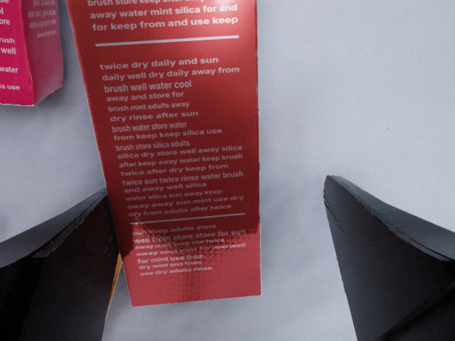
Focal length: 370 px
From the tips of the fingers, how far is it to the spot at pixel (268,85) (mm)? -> Around 44 mm
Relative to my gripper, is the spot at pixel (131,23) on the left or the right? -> Left
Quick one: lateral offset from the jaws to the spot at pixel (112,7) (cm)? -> 3.0 cm to the left
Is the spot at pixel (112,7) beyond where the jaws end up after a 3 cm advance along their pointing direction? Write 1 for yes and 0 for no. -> 0
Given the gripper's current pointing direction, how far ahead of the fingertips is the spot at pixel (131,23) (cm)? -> Around 1.5 cm
